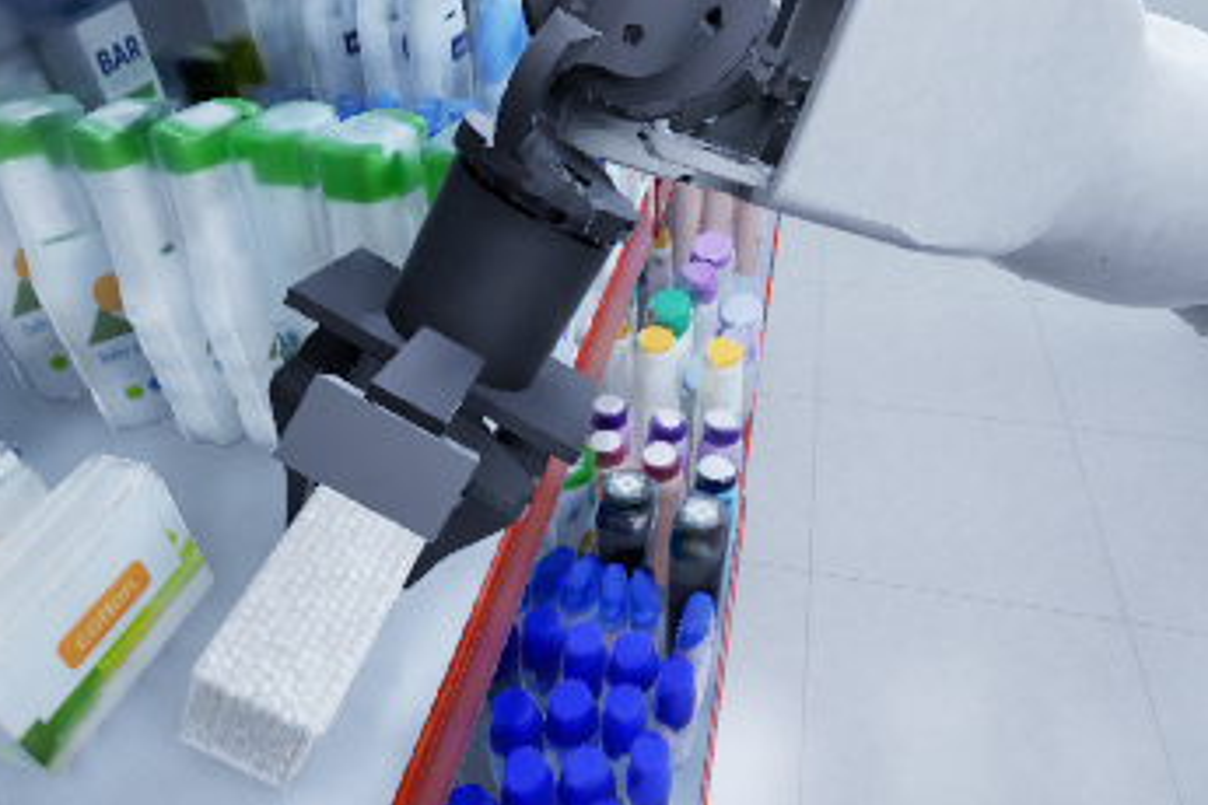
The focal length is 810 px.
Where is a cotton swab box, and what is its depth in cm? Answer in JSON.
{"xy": [320, 610], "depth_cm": 27.7}
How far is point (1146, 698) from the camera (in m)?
1.469
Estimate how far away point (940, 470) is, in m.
1.920
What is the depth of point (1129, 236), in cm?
29.9
